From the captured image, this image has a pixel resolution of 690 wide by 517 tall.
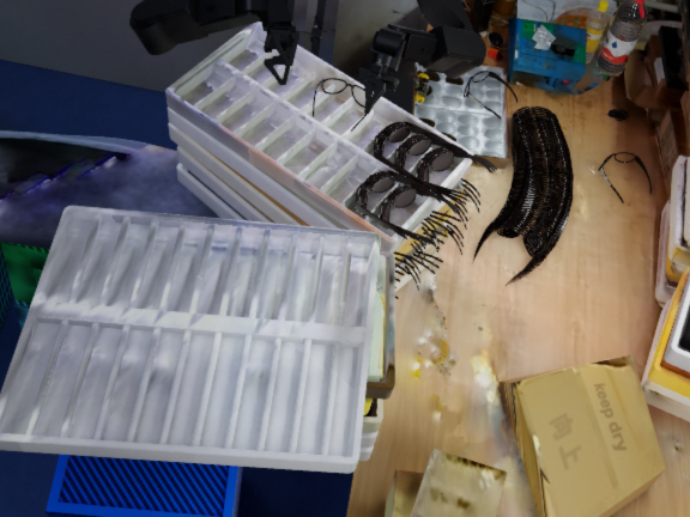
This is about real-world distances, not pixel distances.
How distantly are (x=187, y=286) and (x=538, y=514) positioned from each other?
0.982 meters

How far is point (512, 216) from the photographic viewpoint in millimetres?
2921

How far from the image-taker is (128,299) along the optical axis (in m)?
2.148

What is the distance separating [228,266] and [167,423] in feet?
1.318

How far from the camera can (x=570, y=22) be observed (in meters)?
3.370

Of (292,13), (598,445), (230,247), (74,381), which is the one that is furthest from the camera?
(292,13)

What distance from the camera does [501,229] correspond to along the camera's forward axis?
9.598 feet

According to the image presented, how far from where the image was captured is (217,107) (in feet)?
8.564

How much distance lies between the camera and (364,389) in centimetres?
206.1

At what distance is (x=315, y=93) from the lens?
2.551m

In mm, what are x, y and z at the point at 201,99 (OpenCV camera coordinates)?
(-357, -395, 2577)

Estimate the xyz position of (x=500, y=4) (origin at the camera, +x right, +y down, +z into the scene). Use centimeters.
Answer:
(51.6, -84.8, 342.9)

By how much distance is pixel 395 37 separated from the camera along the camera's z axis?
2513 mm

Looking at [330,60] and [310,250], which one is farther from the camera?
[330,60]

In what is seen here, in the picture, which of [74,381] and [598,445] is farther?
[598,445]

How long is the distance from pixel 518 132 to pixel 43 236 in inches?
56.10

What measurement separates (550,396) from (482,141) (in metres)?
0.939
